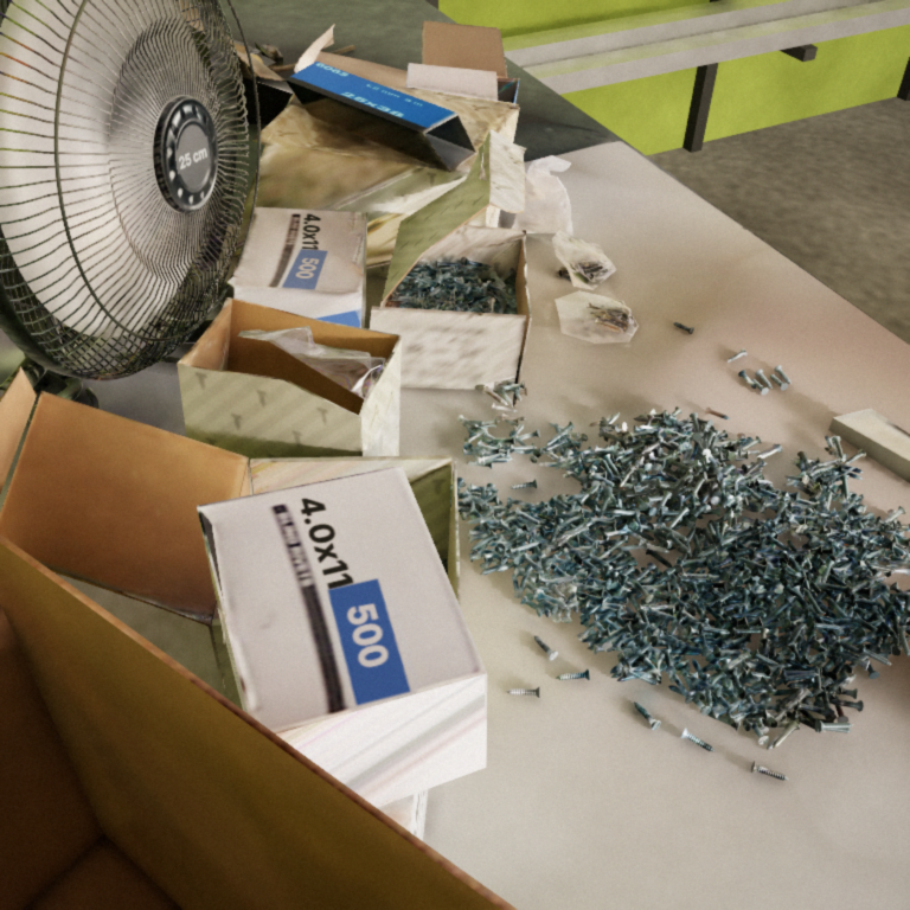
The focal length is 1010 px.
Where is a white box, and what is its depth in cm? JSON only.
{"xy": [383, 711], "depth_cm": 38.8}
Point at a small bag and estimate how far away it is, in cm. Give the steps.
Pixel: (606, 315)
Edge pixels: (557, 310), (637, 328)
Apparent size = √((637 − 557)² + (328 − 310)²) = 82 px
Real size ≈ 7.2 cm
Distance from the camera = focal length × real size ÷ apparent size = 1010 × 7.2 ÷ 82 = 88.7 cm
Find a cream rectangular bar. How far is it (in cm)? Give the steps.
Pixel: (872, 434)
Edge pixels: (867, 456), (890, 421)
Apparent size = √((890 − 867)² + (456 − 421)²) = 42 px
Real size ≈ 3.2 cm
Distance from the camera = focal length × real size ÷ apparent size = 1010 × 3.2 ÷ 42 = 77.0 cm
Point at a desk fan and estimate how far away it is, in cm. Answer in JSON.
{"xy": [71, 231], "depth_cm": 61.8}
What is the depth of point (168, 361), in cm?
82.3
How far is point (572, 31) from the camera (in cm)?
238.5
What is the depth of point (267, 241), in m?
0.790
